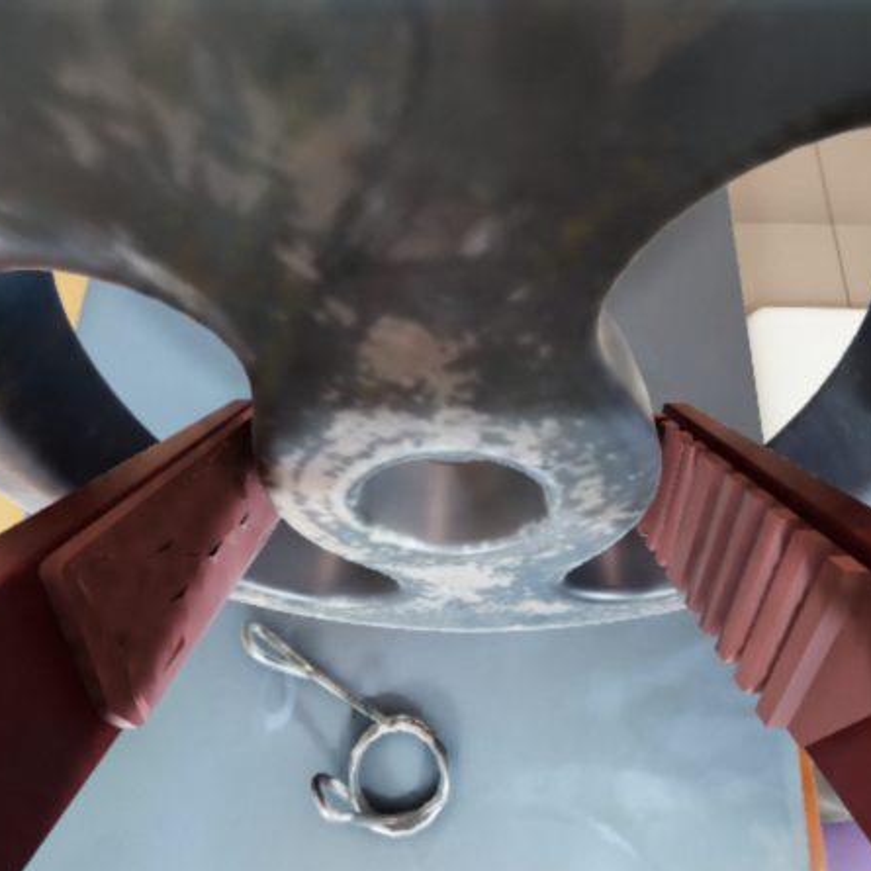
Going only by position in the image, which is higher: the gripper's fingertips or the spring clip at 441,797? the gripper's fingertips
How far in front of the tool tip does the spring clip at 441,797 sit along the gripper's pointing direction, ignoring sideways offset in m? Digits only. 0.031
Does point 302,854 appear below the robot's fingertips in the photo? yes
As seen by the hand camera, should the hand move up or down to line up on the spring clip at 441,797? down
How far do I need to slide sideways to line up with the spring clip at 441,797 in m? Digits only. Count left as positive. +0.004
